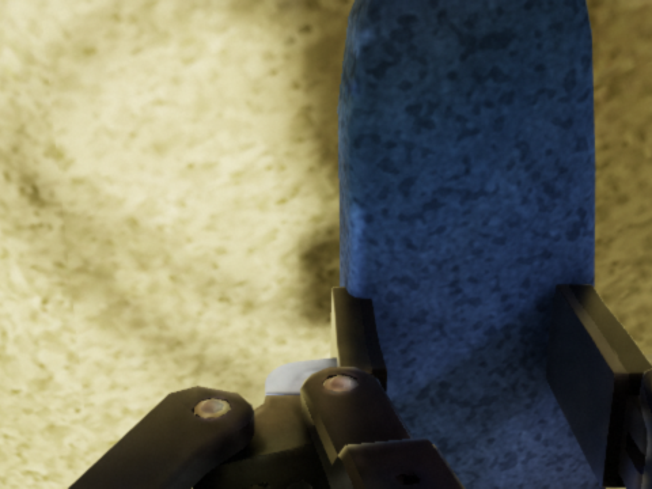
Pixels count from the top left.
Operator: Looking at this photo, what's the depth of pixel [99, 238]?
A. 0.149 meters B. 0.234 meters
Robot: B. 0.234 meters
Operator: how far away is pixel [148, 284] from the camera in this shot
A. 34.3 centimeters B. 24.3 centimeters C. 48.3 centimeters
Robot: B. 24.3 centimeters
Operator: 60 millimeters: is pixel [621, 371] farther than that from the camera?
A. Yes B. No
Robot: A. Yes
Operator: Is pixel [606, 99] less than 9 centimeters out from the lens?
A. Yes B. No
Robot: B. No
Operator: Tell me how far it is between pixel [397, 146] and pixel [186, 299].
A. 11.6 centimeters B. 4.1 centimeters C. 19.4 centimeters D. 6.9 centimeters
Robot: A. 11.6 centimeters
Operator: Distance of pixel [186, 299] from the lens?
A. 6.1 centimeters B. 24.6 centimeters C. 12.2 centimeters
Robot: B. 24.6 centimeters
